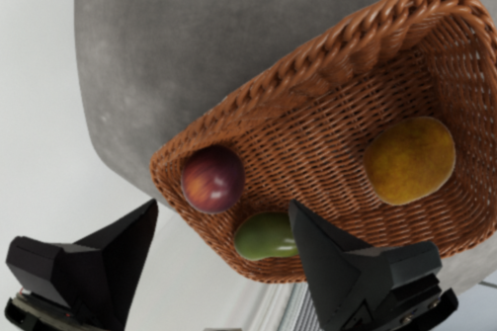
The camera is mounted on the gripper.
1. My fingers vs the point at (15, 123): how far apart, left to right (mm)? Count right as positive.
-326
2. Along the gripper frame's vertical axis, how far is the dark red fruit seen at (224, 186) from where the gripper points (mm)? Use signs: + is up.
-15
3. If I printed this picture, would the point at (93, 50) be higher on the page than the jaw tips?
yes
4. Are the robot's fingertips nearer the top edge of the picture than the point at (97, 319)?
yes
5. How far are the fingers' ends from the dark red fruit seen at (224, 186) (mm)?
55
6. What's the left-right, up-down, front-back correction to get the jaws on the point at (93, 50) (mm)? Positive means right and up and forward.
(-193, 122, 189)
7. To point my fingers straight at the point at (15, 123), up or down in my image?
up
